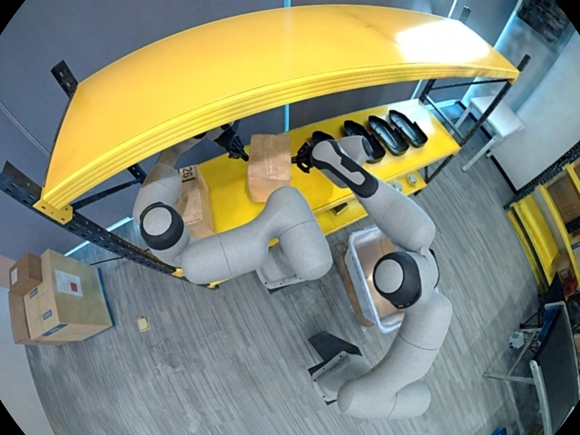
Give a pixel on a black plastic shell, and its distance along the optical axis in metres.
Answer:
(379, 124), 1.295 metres

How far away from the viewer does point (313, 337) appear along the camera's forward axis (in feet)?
4.857

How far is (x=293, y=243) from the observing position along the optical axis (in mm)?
543

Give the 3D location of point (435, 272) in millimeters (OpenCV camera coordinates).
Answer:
(333, 125, 460)

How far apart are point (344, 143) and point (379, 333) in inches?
57.64

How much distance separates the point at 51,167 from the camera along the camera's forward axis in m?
0.314

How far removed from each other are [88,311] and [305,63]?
80.42 inches

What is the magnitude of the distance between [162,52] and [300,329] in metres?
1.708

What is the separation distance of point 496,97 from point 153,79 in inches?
63.22

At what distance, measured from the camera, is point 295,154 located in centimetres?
119.3

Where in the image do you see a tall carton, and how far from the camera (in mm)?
(63, 302), 1005 mm

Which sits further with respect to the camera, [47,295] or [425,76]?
[47,295]

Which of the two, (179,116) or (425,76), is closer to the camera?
(179,116)

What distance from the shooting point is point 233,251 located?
494mm

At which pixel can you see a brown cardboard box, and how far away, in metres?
(269, 149), 0.924 metres

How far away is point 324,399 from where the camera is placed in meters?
0.691

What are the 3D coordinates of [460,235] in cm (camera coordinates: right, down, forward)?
(163.4, 17.1, 184.6)

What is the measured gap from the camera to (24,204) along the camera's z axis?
9.98 inches

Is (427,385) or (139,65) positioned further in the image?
(427,385)

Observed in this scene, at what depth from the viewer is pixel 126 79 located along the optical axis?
42.1cm
